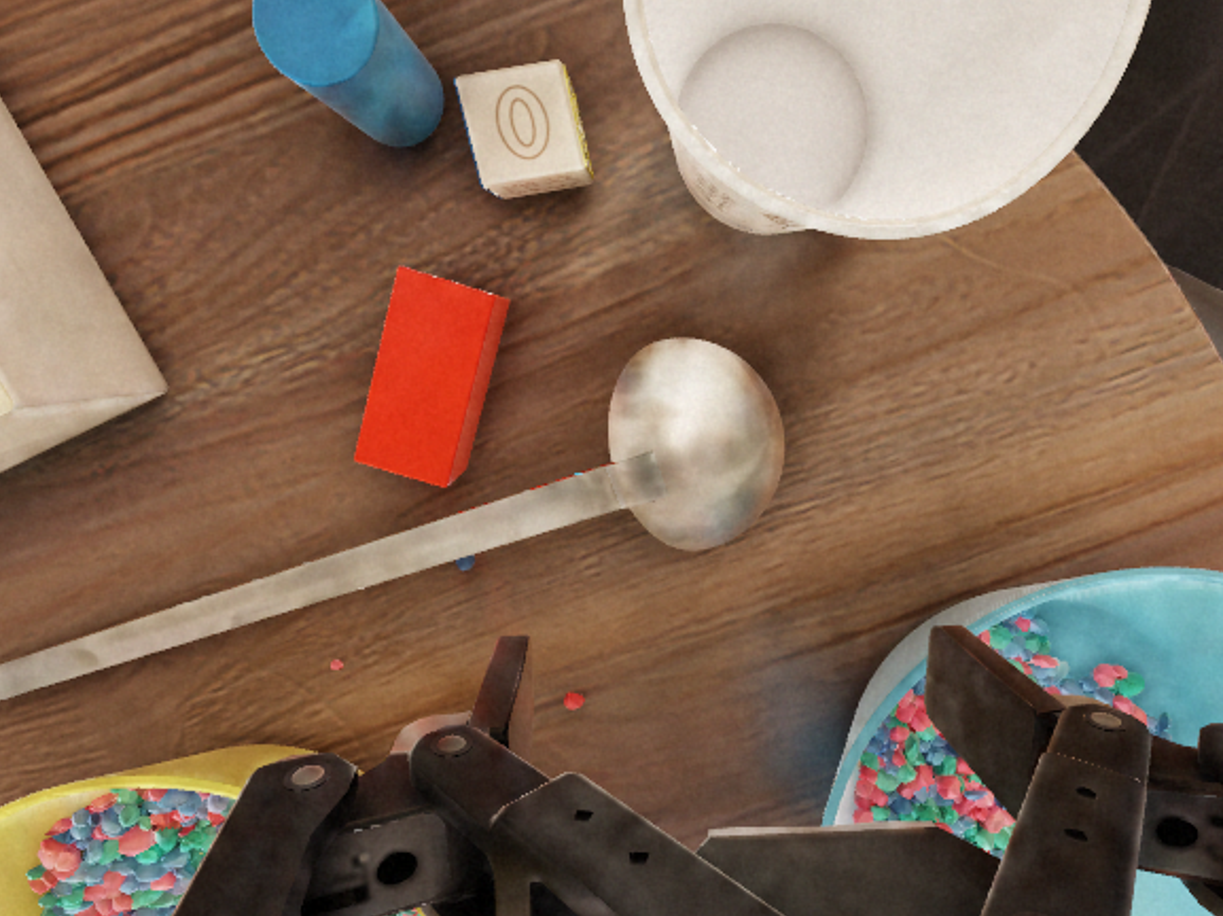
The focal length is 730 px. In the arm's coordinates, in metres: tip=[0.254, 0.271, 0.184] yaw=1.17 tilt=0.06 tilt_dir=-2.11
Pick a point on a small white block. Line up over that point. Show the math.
Small white block: pixel (520, 111)
Where the gripper would land: (691, 537)
Offset right in the image ≈ -0.052 m
Offset up in the image ≈ 0.130 m
Image right, in the arm's axes = (cos(yaw), sin(yaw)) = (cos(1.17), sin(1.17)) = (0.390, 0.921)
Image up, in the arm's axes = (-sin(yaw), cos(yaw)) = (-0.921, 0.390)
Move = offset right × image right + offset up × image up = -0.052 × (0.390, 0.921) + 0.130 × (-0.921, 0.390) = (-0.140, 0.003) m
Target = tip + move = (0.254, 0.271) + (-0.140, 0.003) = (0.114, 0.274) m
Distance to move = √((-0.140)² + 0.003²) = 0.140 m
Lined up before the move (within 0.02 m)? 0.140 ≥ 0.02, so no
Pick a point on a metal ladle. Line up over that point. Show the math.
Metal ladle: pixel (728, 471)
Where the gripper would land: (691, 537)
Offset right in the image ≈ 0.005 m
Offset up in the image ≈ 0.034 m
Image right, in the arm's axes = (cos(yaw), sin(yaw)) = (cos(1.17), sin(1.17)) = (0.390, 0.921)
Image up, in the arm's axes = (-sin(yaw), cos(yaw)) = (-0.921, 0.390)
Move = offset right × image right + offset up × image up = 0.005 × (0.390, 0.921) + 0.034 × (-0.921, 0.390) = (-0.029, 0.018) m
Target = tip + move = (0.254, 0.271) + (-0.029, 0.018) = (0.225, 0.289) m
Distance to move = √((-0.029)² + 0.018²) = 0.034 m
Lined up before the move (within 0.02 m)? 0.034 ≥ 0.02, so no
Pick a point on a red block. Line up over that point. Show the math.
Red block: pixel (420, 363)
Where the gripper would land: (691, 537)
Offset right in the image ≈ -0.084 m
Offset up in the image ≈ 0.061 m
Image right, in the arm's axes = (cos(yaw), sin(yaw)) = (cos(1.17), sin(1.17)) = (0.390, 0.921)
Image up, in the arm's axes = (-sin(yaw), cos(yaw)) = (-0.921, 0.390)
Move = offset right × image right + offset up × image up = -0.084 × (0.390, 0.921) + 0.061 × (-0.921, 0.390) = (-0.089, -0.054) m
Target = tip + move = (0.254, 0.271) + (-0.089, -0.054) = (0.165, 0.217) m
Distance to move = √((-0.089)² + (-0.054)²) = 0.104 m
Lined up before the move (within 0.02 m)? 0.104 ≥ 0.02, so no
